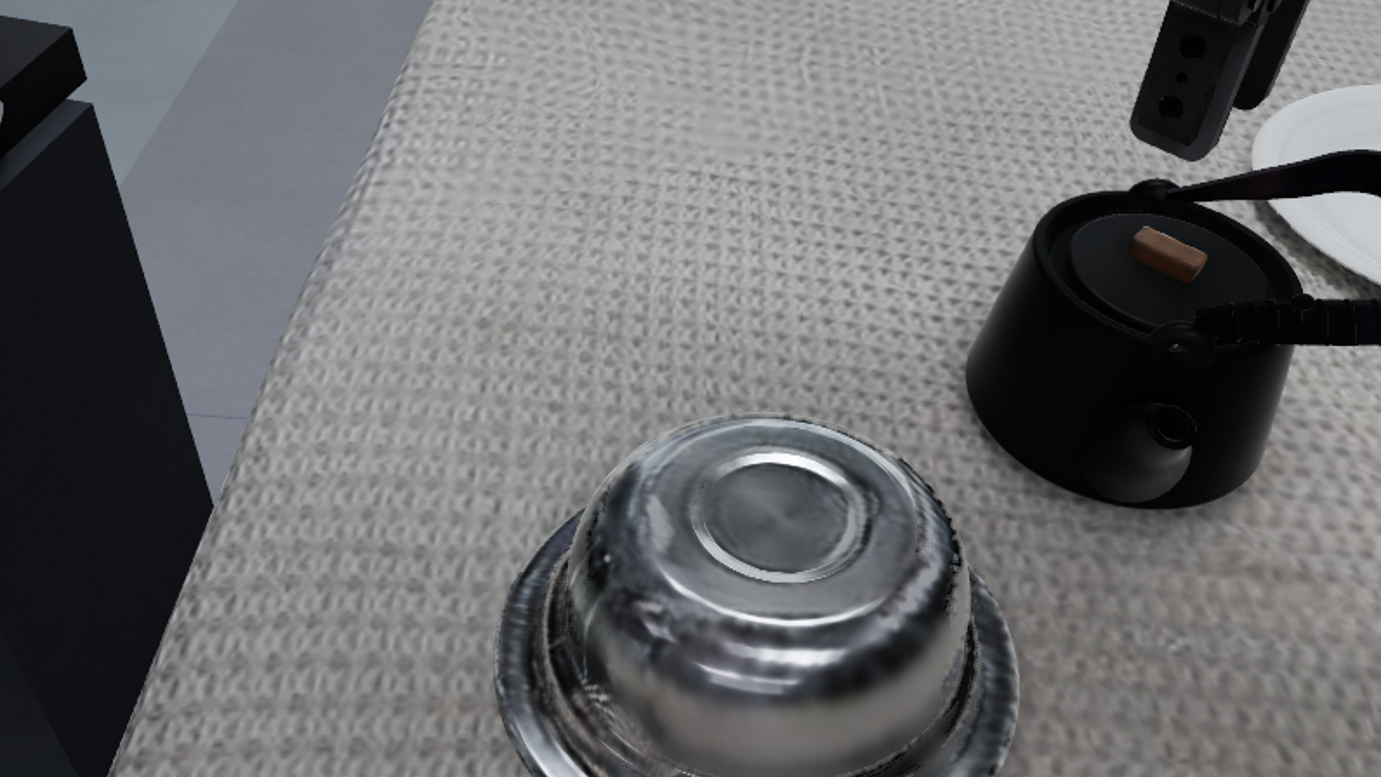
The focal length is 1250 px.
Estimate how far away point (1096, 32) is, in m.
0.590
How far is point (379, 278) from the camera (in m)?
0.393
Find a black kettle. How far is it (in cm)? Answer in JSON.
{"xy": [1180, 451], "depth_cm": 32.1}
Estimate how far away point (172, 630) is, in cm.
30.0
